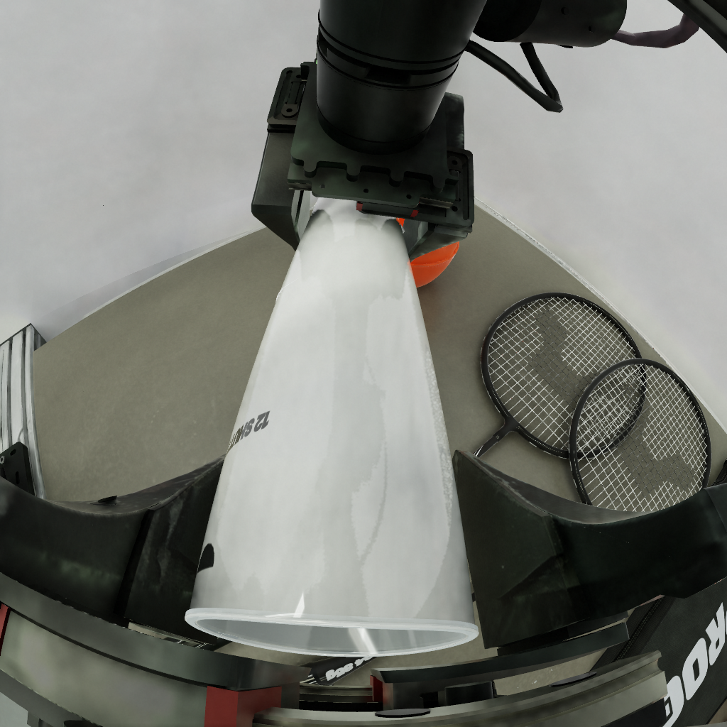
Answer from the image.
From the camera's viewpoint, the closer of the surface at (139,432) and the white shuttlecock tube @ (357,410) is the white shuttlecock tube @ (357,410).
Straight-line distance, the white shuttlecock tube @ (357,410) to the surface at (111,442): 34.5 cm.
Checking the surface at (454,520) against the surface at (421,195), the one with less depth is the surface at (454,520).
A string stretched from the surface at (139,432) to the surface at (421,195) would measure 32.7 cm.
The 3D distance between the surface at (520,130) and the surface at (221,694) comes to 61.4 cm.
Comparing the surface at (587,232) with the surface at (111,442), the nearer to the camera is the surface at (111,442).
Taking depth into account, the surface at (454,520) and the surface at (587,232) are 52.8 cm apart.
